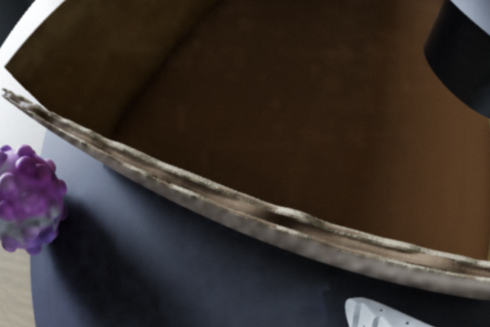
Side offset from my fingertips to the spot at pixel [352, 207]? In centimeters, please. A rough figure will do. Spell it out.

three centimetres to the right

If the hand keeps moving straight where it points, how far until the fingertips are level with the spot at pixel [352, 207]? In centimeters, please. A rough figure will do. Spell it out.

four centimetres

